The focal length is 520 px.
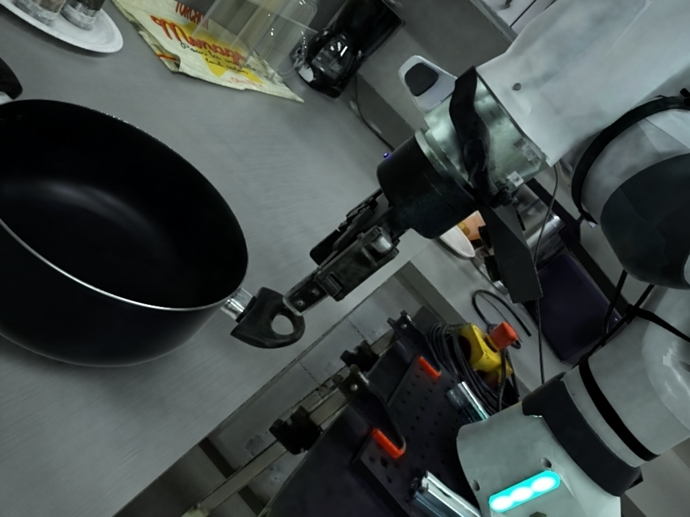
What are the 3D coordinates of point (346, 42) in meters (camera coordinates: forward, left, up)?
(1.547, -0.005, 0.649)

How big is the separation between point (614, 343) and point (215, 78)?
890mm

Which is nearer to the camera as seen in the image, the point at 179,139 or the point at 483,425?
the point at 483,425

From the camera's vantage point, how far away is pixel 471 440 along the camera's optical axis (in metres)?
0.585

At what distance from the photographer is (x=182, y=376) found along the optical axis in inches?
19.46

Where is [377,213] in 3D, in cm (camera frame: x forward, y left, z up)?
(39.6, -2.5, 3.5)

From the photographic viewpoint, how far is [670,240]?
30.4 centimetres

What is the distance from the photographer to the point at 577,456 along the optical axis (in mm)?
508

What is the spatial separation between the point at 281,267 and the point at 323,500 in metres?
0.370

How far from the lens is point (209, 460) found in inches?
61.32

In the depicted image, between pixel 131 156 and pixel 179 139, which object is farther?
pixel 179 139

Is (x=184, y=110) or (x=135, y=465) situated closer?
(x=135, y=465)

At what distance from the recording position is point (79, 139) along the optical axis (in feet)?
1.694

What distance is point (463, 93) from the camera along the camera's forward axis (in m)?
0.345

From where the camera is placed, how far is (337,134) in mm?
1439

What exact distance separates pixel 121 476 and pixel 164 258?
0.255 m

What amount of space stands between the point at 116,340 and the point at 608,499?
493 mm
